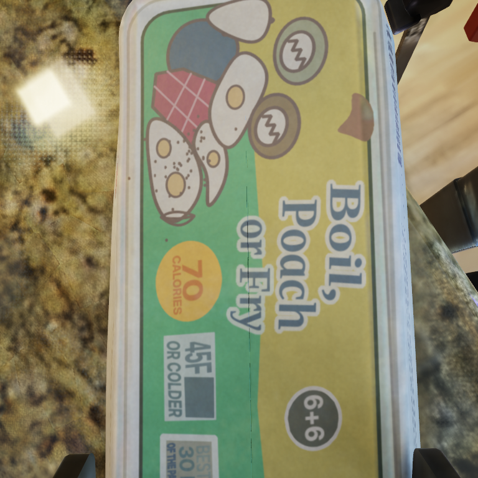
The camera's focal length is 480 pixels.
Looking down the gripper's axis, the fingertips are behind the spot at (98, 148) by 10 cm.
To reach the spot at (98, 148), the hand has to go left.
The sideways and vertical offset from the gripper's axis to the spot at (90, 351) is 7 cm to the left and 0 cm up.
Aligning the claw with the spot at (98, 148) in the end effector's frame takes 7 cm to the left and 9 cm up.
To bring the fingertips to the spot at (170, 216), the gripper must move 3 cm to the left, 7 cm up and 2 cm forward.
